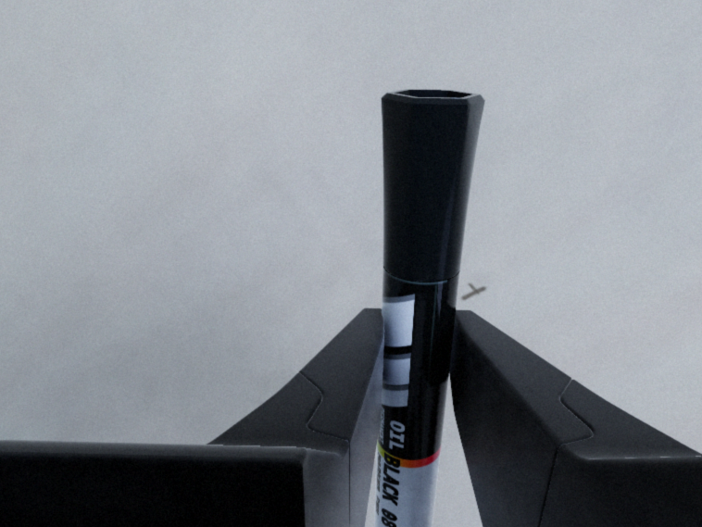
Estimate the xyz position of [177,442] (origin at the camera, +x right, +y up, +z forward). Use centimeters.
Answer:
(-10.1, -10.5, 30.5)

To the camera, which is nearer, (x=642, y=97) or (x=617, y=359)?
(x=642, y=97)

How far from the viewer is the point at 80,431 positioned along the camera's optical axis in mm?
335

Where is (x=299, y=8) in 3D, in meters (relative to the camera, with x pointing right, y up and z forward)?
(-0.018, 0.090, 0.191)

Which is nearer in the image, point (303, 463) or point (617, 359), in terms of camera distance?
point (303, 463)

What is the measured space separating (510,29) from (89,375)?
285mm

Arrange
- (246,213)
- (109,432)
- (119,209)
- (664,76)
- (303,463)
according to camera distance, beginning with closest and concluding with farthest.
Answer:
1. (303,463)
2. (664,76)
3. (246,213)
4. (119,209)
5. (109,432)

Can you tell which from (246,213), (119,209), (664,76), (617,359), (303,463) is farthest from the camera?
(119,209)

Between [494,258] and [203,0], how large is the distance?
14.6 cm

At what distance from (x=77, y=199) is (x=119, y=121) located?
2.03 inches

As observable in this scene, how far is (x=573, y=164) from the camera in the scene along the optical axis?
0.18m

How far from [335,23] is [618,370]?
0.542 ft

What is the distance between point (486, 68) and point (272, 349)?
0.16 m

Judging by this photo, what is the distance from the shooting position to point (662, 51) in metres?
0.16

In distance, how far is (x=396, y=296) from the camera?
0.10m

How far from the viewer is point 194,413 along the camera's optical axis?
29.1cm

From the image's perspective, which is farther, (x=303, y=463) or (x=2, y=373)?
(x=2, y=373)

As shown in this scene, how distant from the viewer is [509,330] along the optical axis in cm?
20.7

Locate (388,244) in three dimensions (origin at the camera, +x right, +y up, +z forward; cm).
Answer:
(0.7, 0.3, 9.5)

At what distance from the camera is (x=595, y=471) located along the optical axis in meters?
0.05

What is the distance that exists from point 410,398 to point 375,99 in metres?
0.12

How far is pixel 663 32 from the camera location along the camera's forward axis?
6.13 inches

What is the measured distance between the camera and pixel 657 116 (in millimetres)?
164
